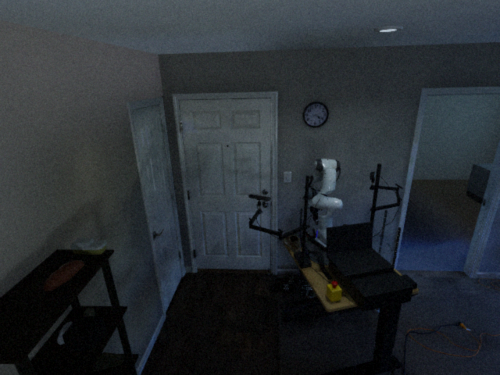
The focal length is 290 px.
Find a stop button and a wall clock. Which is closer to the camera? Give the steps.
Stop button: at (334, 289), depth ≈ 184.9 cm
Wall clock: at (311, 115), depth ≈ 282.0 cm
Compare the depths: 184.9 < 282.0
Closer to the camera: stop button
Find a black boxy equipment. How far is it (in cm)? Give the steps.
Position in the image: (358, 248)
Edges: (353, 224), (362, 274)
Size in the image = √((362 − 353)² + (274 − 224)²) = 51 px
Actual size ≈ 37.0 cm
Distance from the camera = focal length × actual size ÷ size in the image = 290 × 37.0 ÷ 51 = 210.4 cm
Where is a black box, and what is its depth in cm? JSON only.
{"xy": [365, 290], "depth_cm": 179.0}
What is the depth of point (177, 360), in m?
2.464
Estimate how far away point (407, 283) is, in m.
1.829
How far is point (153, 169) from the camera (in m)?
2.673
